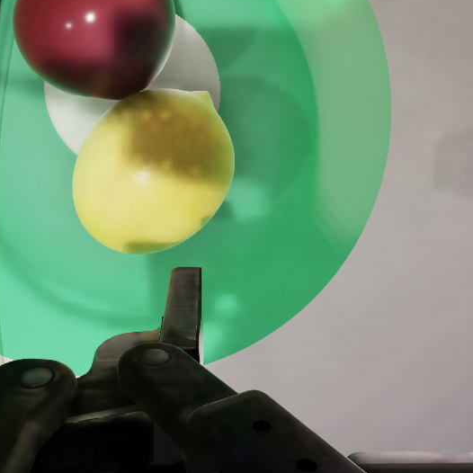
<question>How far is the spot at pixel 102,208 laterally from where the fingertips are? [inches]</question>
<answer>left: 2.7</answer>
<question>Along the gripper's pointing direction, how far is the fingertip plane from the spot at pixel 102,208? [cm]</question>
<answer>5.7</answer>
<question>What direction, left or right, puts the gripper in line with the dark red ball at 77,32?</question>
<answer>left</answer>
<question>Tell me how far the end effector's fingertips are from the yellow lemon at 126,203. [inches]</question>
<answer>3.2</answer>
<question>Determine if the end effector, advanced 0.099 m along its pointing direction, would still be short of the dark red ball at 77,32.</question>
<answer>no</answer>
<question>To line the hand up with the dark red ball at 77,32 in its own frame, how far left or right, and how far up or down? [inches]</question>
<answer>left: 2.9 / up: 2.2</answer>
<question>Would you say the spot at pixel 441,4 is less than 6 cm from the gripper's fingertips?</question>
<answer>no</answer>
